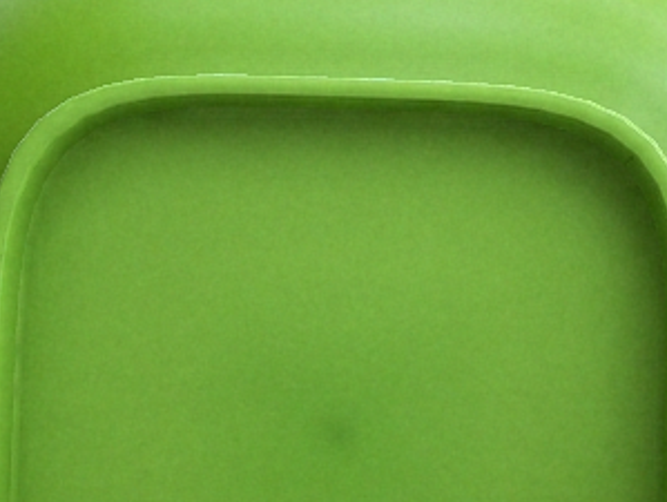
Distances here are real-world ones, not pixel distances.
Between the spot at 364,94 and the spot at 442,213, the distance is 1.0 centimetres.
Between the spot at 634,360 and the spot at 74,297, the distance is 3.9 centimetres.
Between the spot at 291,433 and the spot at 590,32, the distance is 3.6 centimetres.
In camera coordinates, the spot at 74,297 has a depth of 8.6 centimetres.
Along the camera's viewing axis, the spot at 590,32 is 8.7 centimetres out.
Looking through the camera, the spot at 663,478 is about 8.3 centimetres away.
